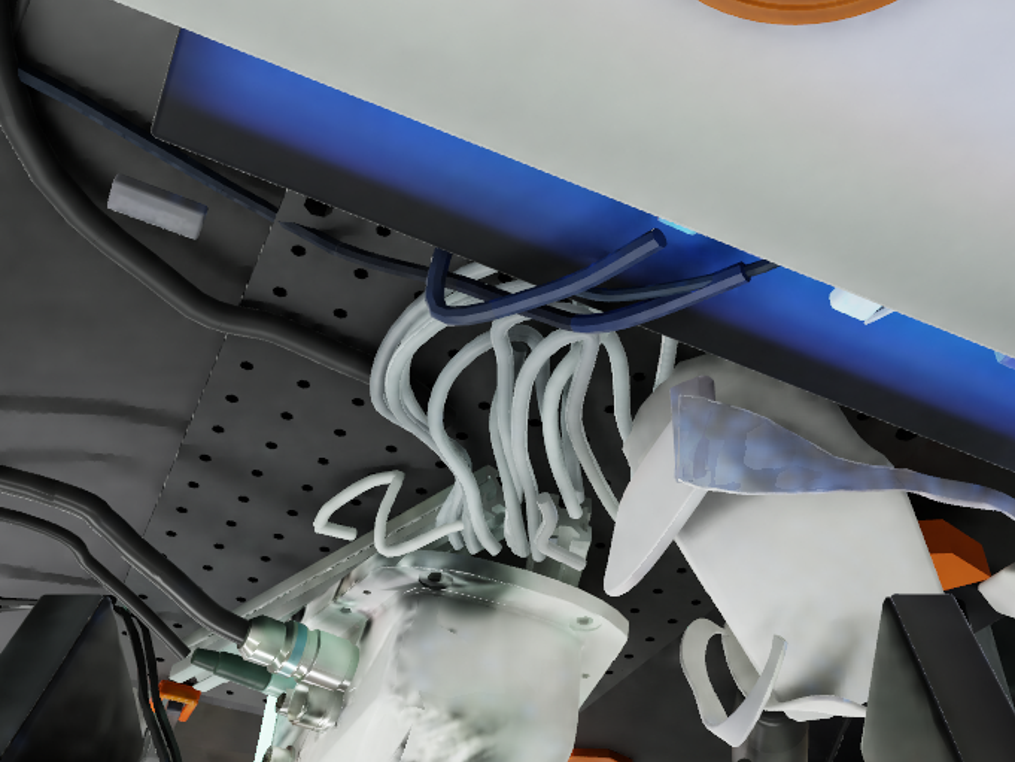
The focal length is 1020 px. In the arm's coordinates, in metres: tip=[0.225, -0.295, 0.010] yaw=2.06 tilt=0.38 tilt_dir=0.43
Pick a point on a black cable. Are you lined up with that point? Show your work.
Black cable: pixel (230, 631)
Spot straight below the gripper: (543, 88)
Error right in the picture ≈ -0.156 m
Error up in the picture ≈ -0.331 m
Picture right, in the arm's axes = (cos(yaw), sin(yaw)) = (cos(2.06), sin(2.06)) = (-0.470, 0.883)
Picture up, in the arm's axes = (-sin(yaw), cos(yaw)) = (-0.883, -0.470)
Move = error right × picture right + error up × picture up = -0.156 × (-0.470, 0.883) + (-0.331) × (-0.883, -0.470) = (0.366, 0.018) m
New position = tip + move = (0.225, -0.295) + (0.366, 0.018) = (0.591, -0.277) m
Length of the move = √(0.366² + 0.018²) = 0.366 m
Lined up (within 0.02 m)? 0.366 ≥ 0.02, so no
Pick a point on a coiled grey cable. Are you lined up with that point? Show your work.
Coiled grey cable: pixel (398, 409)
Spot straight below the gripper: (543, 88)
Error right in the picture ≈ -0.071 m
Error up in the picture ≈ -0.224 m
Picture right, in the arm's axes = (cos(yaw), sin(yaw)) = (cos(2.06), sin(2.06)) = (-0.470, 0.883)
Picture up, in the arm's axes = (-sin(yaw), cos(yaw)) = (-0.883, -0.470)
Move = error right × picture right + error up × picture up = -0.071 × (-0.470, 0.883) + (-0.224) × (-0.883, -0.470) = (0.231, 0.043) m
New position = tip + move = (0.225, -0.295) + (0.231, 0.043) = (0.456, -0.252) m
Length of the move = √(0.231² + 0.043²) = 0.235 m
Lined up (within 0.02 m)? 0.235 ≥ 0.02, so no
